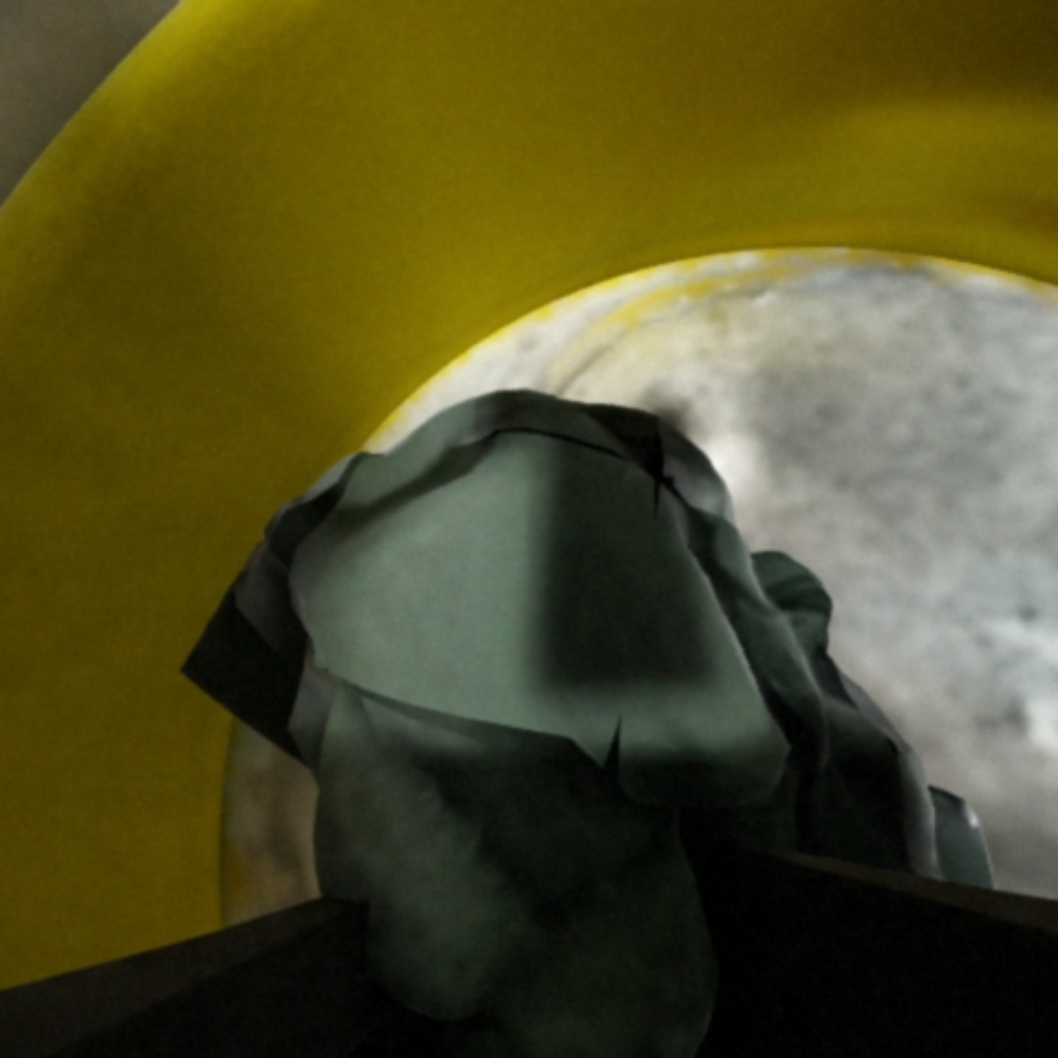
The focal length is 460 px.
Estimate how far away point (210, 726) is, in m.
0.127
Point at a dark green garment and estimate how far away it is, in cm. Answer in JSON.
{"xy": [677, 702], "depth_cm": 4.9}
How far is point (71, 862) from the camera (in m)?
0.102
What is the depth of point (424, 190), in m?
0.102
